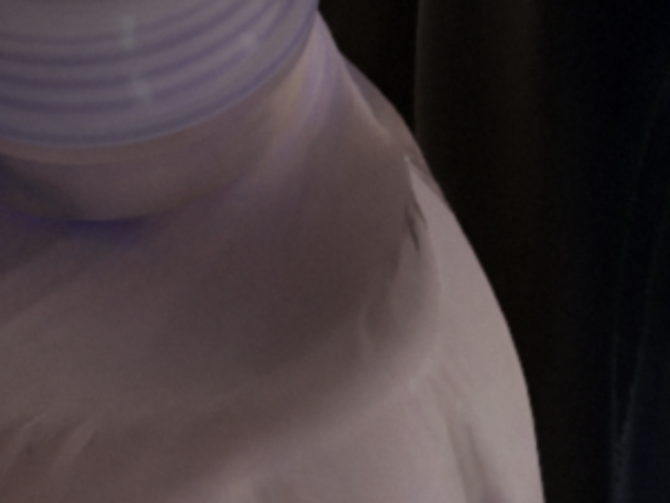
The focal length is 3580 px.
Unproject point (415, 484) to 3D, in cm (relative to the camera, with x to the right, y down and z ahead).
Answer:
(0.8, 2.2, 34.6)

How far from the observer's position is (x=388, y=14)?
23.40 inches

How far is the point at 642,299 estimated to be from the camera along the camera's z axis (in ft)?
1.507

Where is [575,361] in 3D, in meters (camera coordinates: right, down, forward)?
(0.032, 0.015, 0.479)

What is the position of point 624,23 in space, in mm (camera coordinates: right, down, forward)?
(35, -27, 428)

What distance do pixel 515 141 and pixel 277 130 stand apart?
0.277 ft

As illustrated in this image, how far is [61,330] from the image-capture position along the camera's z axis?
371 millimetres

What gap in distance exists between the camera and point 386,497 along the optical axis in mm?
344

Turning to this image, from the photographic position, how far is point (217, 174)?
391 mm

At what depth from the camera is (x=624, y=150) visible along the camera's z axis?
1.453 ft

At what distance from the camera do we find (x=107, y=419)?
1.141 ft

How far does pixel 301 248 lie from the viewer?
38.8cm

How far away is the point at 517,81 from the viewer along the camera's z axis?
0.465 m
